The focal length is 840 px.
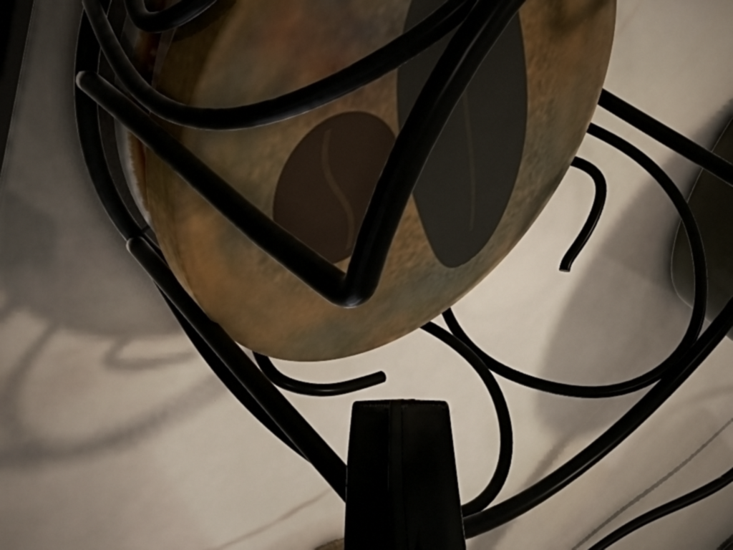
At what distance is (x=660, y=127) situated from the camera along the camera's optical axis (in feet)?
0.586

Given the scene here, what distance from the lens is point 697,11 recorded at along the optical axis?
257 millimetres

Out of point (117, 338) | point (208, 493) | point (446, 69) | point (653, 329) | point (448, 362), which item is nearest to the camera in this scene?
point (446, 69)

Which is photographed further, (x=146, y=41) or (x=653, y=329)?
(x=653, y=329)

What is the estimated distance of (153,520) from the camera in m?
0.228

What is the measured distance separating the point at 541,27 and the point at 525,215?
0.045 metres

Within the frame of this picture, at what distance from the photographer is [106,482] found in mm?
207

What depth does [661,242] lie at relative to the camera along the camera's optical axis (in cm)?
33.6

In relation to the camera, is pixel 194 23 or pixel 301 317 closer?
pixel 194 23

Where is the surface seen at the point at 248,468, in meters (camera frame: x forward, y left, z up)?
(0.242, 0.034, -0.056)

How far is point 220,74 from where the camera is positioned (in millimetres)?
114

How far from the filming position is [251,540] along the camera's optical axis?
26.6cm

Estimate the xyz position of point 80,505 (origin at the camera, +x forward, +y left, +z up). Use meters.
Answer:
(0.206, 0.070, -0.056)

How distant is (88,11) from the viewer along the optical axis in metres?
0.126

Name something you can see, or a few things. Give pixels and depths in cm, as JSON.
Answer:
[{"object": "wire coaster basket", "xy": [291, 426], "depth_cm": 12.5}]

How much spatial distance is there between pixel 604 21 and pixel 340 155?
63mm

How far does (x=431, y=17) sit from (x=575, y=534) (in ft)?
1.522

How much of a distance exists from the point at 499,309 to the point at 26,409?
0.158 m
